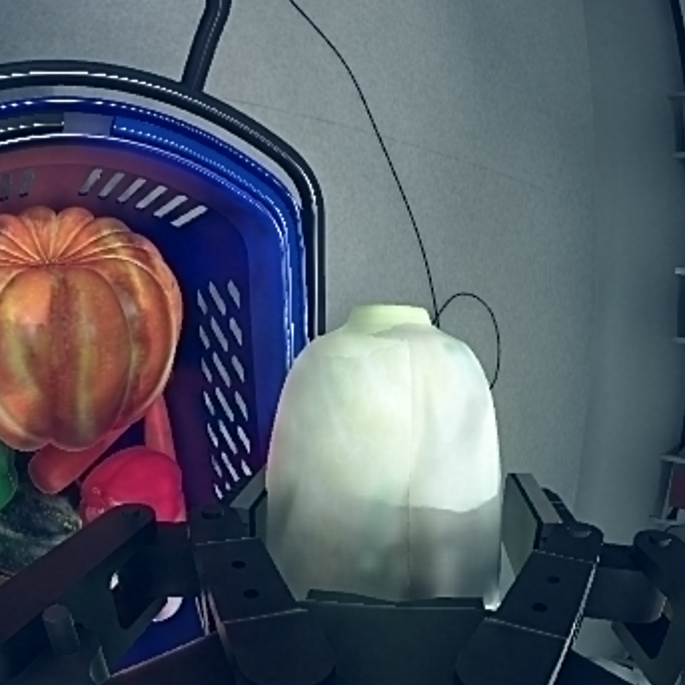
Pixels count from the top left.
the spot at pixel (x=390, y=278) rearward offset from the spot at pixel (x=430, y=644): 81.9 centimeters
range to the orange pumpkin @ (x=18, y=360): 24.0 centimeters
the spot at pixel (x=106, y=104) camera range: 22.8 centimeters
